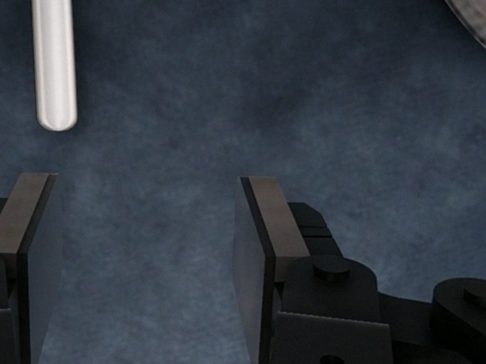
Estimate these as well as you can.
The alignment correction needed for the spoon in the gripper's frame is 22 mm left and 30 mm up.
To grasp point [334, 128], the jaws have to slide right.
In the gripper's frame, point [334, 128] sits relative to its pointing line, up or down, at 6 mm up.
